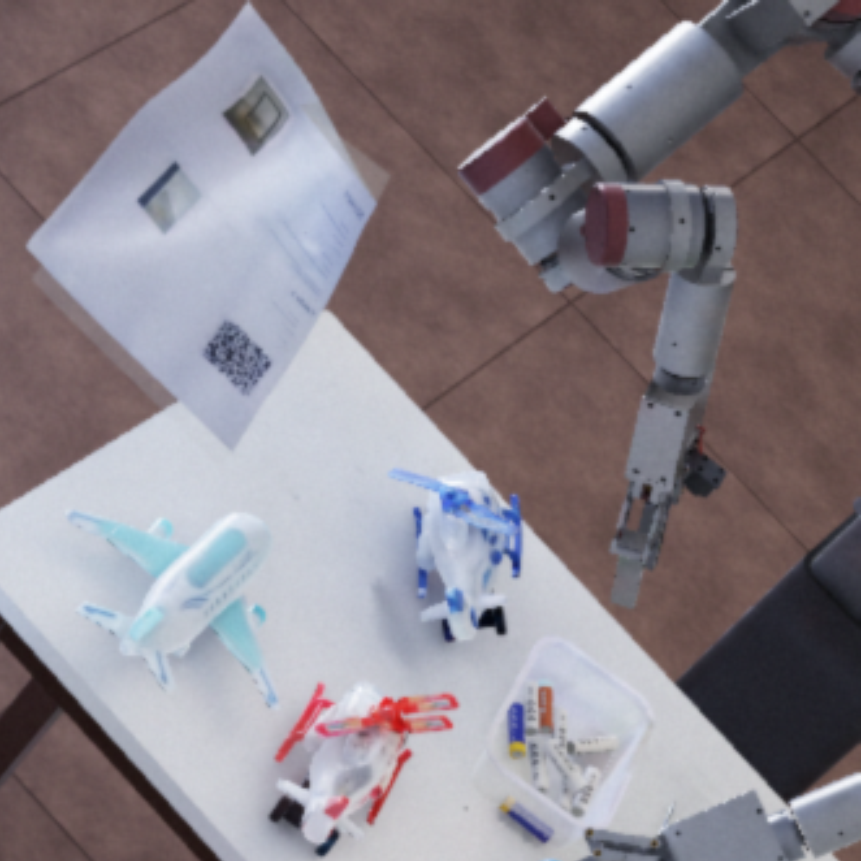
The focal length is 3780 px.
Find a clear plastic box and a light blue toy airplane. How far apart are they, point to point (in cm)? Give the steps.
Clear plastic box: at (615, 703), depth ≈ 323.5 cm
Light blue toy airplane: at (185, 602), depth ≈ 301.8 cm
Difference across the image ≈ 37.8 cm
Depth difference = 323.5 − 301.8 = 21.7 cm
Total distance = √(difference across the image² + depth difference²) = √(37.8² + 21.7²) = 43.6 cm
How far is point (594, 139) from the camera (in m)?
3.183
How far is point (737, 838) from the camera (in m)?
3.000
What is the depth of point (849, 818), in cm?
298.0
